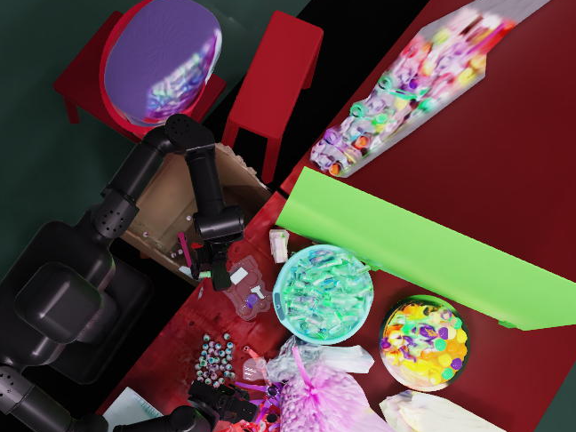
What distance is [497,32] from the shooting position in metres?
2.390

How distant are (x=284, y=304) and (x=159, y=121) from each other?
2.635 ft

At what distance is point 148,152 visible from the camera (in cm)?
165.3

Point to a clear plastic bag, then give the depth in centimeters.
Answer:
(339, 361), 188.1 centimeters

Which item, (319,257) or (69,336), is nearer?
(69,336)

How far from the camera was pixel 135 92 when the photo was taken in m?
2.193

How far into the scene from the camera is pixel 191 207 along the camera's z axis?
2478 millimetres

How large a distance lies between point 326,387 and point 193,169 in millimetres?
737

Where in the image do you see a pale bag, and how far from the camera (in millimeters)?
(423, 422), 1889 millimeters

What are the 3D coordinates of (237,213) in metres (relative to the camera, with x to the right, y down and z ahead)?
(-0.131, -0.006, 1.656)

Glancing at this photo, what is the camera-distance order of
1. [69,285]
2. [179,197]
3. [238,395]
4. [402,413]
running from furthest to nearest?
[179,197] > [402,413] > [238,395] > [69,285]

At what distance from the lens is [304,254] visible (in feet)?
6.564

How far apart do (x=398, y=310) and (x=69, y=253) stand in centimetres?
101.4

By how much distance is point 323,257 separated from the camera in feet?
6.524

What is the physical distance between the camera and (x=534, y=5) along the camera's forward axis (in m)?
2.439

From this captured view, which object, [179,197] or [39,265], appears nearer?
[39,265]

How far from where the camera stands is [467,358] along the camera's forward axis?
1.993 metres

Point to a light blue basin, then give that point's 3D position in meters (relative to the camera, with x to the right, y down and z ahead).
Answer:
(289, 326), at (0.004, 0.337, 1.928)

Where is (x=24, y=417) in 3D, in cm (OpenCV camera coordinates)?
(-63.9, 48.8, 152.5)

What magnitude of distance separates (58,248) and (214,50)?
41.81 inches
